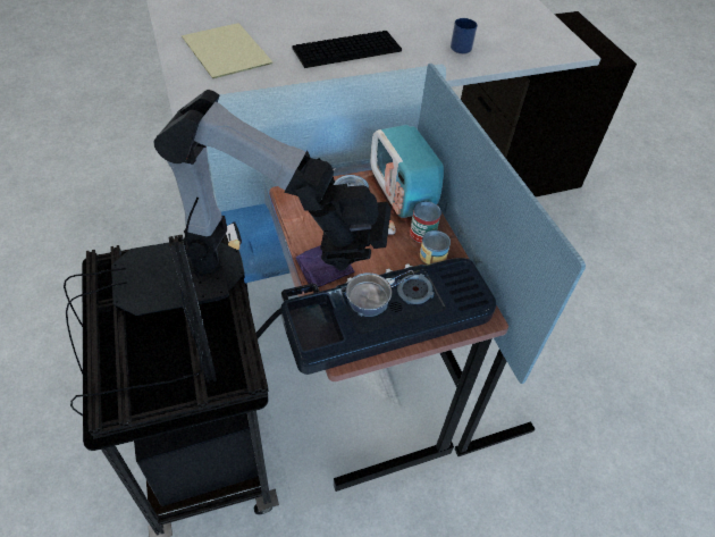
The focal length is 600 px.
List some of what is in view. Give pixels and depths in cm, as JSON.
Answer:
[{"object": "black toy stove", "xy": [316, 315], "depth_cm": 131.7}, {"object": "keyboard", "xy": [362, 43], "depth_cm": 206.1}, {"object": "mug", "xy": [463, 33], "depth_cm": 202.9}, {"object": "silver metal pot", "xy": [378, 295], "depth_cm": 131.1}, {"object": "teal toy microwave", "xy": [408, 176], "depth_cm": 142.5}]

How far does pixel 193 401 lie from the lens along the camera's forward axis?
1.22 meters

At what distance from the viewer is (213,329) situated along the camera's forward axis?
1.35m

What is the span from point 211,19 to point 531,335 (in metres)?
1.62

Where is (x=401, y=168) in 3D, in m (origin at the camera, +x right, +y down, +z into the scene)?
(0.105, -0.240, 1.438)

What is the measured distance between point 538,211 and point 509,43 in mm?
1252

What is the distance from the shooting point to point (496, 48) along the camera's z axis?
6.993 feet

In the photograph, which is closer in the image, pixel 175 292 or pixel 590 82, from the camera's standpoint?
pixel 175 292

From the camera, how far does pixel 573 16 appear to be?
8.109 ft

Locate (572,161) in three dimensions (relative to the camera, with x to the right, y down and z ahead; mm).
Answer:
(936, -464, 2587)

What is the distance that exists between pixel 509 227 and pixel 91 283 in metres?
0.94

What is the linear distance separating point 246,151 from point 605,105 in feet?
6.05

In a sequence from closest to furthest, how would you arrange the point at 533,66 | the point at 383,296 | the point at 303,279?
1. the point at 383,296
2. the point at 303,279
3. the point at 533,66

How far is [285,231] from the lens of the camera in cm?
149.0

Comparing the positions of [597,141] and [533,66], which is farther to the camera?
[597,141]

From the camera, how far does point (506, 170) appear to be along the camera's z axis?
48.03 inches

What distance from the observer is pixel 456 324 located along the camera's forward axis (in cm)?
129.8

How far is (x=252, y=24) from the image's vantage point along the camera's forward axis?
2.14 metres
